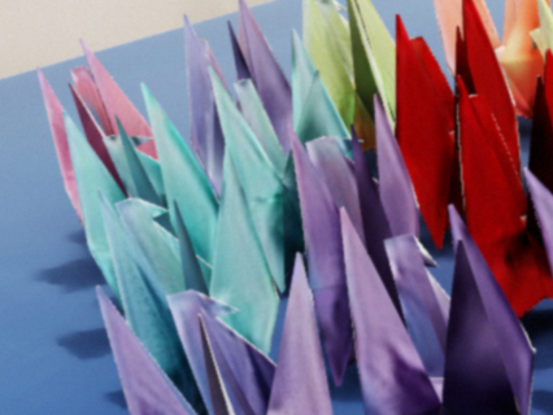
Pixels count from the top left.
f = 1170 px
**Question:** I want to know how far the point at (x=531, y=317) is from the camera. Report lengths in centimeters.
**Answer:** Its depth is about 31.1 cm.

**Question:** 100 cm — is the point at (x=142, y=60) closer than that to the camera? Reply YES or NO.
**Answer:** YES

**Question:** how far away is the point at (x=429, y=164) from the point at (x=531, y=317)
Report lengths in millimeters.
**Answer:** That's roughly 53 mm.

